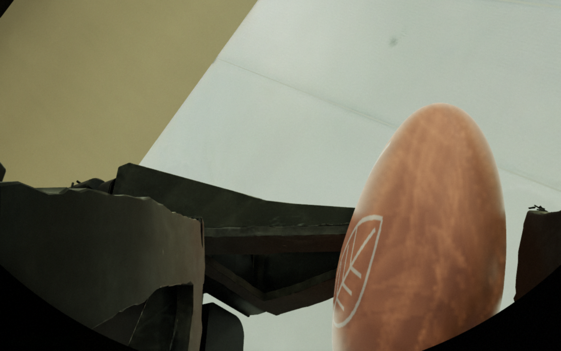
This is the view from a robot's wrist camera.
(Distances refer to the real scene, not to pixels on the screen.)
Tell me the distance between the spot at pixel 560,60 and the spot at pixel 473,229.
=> ~27.9 cm
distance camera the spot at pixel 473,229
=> ~7.1 cm
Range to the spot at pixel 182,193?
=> ~14.9 cm
